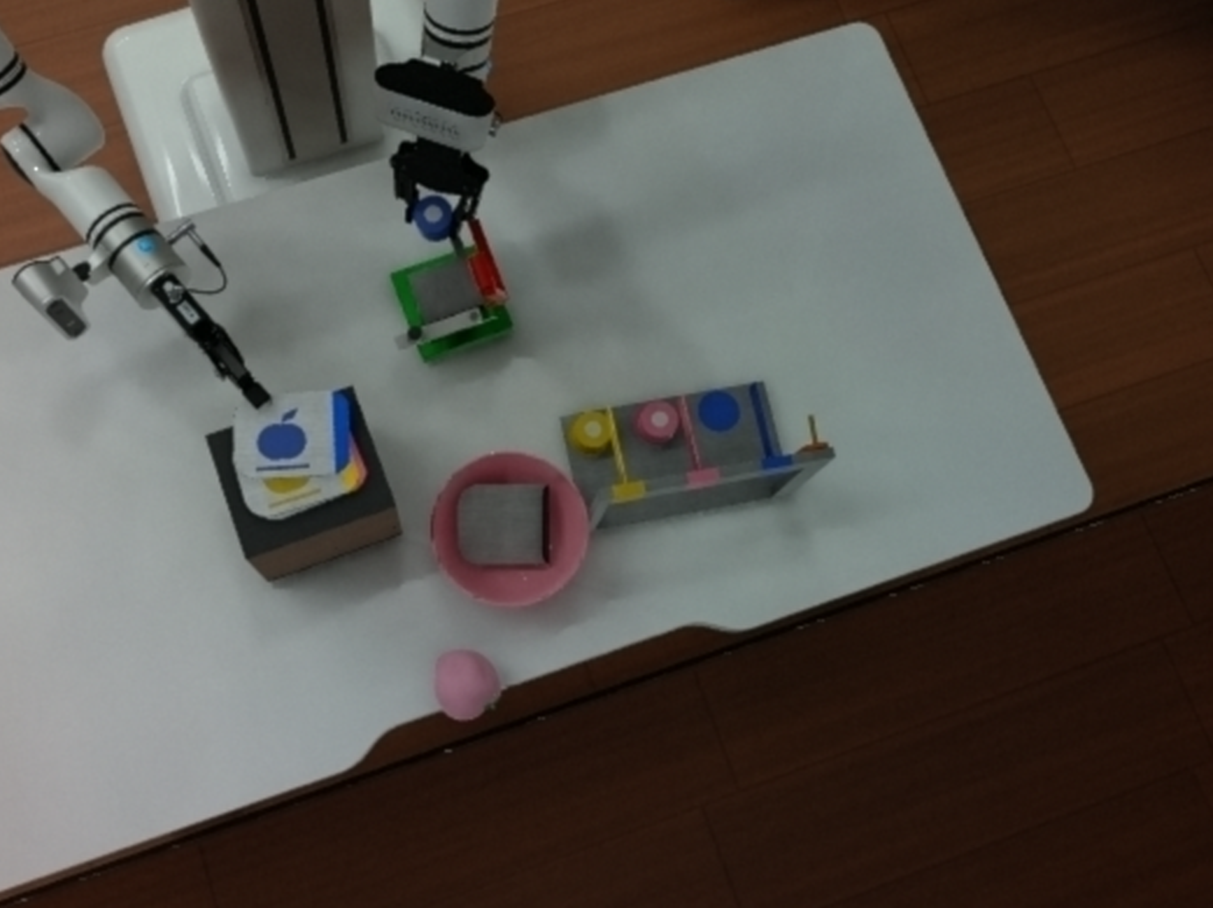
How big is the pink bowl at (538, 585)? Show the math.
Real span: about 15.0 cm
Opposite edges: (431, 529), (589, 529)
Apparent span = 589 - 431 = 158 px
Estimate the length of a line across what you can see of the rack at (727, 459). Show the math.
Real span: about 12.2 cm
Opposite edges: (689, 393), (710, 509)
Apparent span = sqrt((710 - 689)^2 + (509 - 393)^2) = 118 px
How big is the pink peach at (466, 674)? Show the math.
Real span: about 6.3 cm
Opposite edges: (466, 649), (466, 718)
Apparent span = 718 - 649 = 69 px
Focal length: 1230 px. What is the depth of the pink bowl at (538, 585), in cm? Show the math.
Depth = focal length * real span / apparent span = 1230 * 15.0 / 158 = 116.8 cm
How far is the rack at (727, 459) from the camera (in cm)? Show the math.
Depth = focal length * real span / apparent span = 1230 * 12.2 / 118 = 127.2 cm
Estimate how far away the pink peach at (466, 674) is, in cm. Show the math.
Depth = focal length * real span / apparent span = 1230 * 6.3 / 69 = 112.3 cm
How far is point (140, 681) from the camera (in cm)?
117.4
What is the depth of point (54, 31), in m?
2.18
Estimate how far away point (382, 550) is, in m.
1.22
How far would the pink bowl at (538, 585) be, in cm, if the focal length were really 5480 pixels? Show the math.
Depth = focal length * real span / apparent span = 5480 * 15.0 / 158 = 520.3 cm
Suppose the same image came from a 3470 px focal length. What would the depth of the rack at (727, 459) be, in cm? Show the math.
Depth = focal length * real span / apparent span = 3470 * 12.2 / 118 = 358.8 cm
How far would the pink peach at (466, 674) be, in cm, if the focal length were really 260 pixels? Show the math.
Depth = focal length * real span / apparent span = 260 * 6.3 / 69 = 23.7 cm
